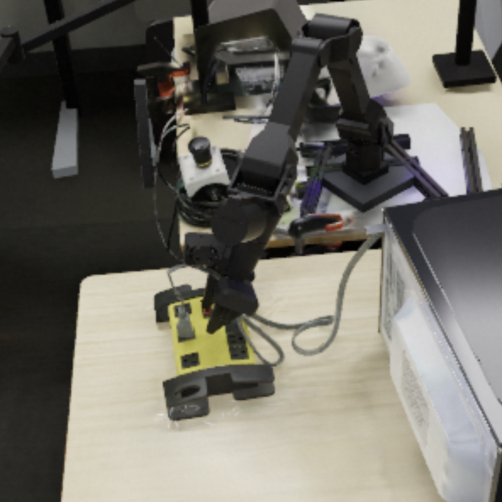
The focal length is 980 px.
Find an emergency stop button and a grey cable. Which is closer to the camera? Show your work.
Emergency stop button: pixel (197, 167), depth ≈ 176.1 cm
Grey cable: pixel (265, 321), depth ≈ 154.5 cm
Compare the depths: 154.5 < 176.1
Answer: grey cable
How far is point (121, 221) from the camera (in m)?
3.141
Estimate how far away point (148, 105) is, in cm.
219.3
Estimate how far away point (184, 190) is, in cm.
181.5
